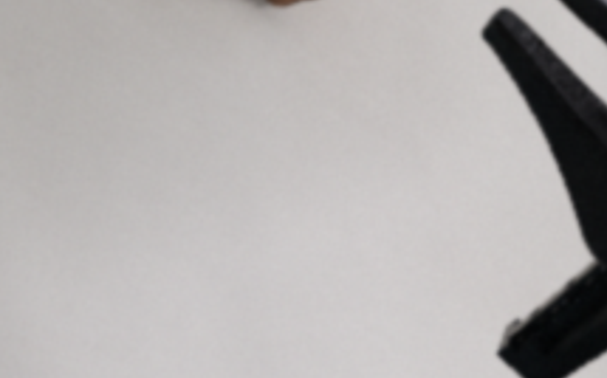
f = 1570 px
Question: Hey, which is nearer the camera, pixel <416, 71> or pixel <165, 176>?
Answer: pixel <165, 176>

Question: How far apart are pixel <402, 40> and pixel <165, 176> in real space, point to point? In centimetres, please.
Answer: 23

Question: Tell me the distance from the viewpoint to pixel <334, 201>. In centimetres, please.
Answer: 63

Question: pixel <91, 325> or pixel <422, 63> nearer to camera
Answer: pixel <91, 325>

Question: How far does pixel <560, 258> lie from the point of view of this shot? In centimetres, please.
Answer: 82

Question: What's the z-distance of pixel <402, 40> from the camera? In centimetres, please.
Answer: 74

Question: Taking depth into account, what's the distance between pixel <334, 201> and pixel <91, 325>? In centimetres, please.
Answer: 18

